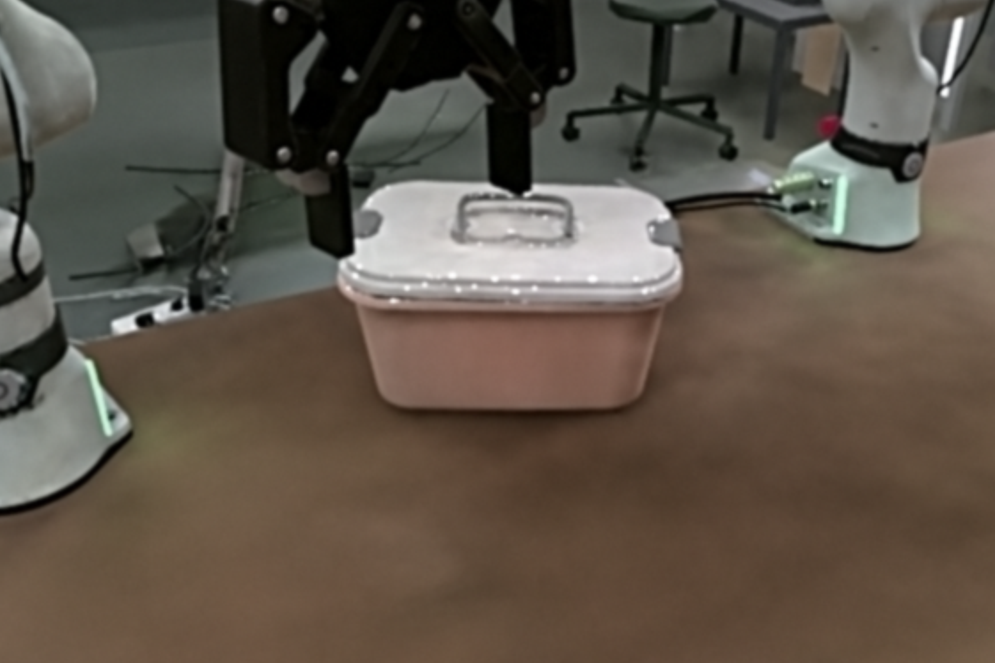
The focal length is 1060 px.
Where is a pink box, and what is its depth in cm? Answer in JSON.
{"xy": [419, 373], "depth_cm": 102.7}
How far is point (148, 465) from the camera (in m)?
0.97
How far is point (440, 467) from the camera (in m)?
0.99
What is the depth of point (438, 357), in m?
1.02
